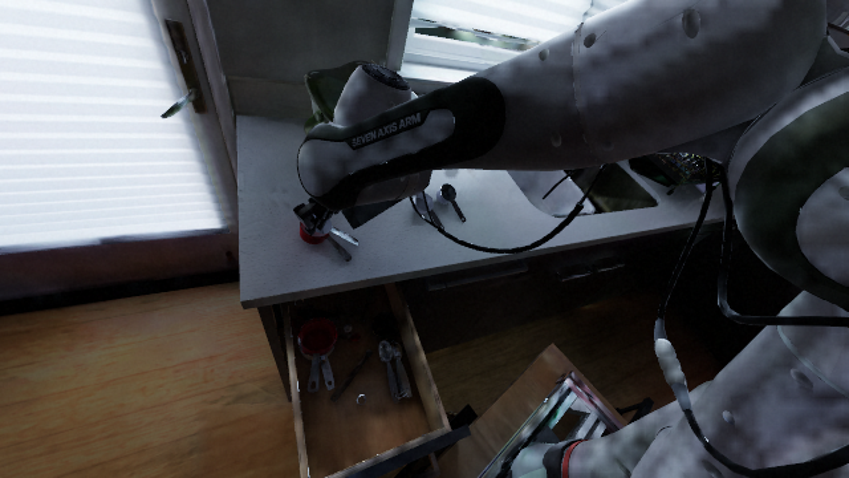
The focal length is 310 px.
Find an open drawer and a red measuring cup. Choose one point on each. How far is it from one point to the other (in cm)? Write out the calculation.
Open drawer: at (409, 429), depth ≈ 64.3 cm
Red measuring cup: at (320, 341), depth ≈ 70.0 cm
Difference in the image plane ≈ 26.4 cm
Depth difference = 70.0 − 64.3 = 5.7 cm
Straight-line distance = √(difference in the image plane² + depth difference²) = √(26.4² + 5.7²) = 27.0 cm
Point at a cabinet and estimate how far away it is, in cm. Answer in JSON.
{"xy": [536, 294], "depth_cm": 128.4}
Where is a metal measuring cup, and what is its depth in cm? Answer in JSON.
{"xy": [447, 195], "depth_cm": 90.3}
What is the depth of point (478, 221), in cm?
87.9
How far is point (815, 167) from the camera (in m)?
0.128
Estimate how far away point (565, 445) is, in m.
0.488
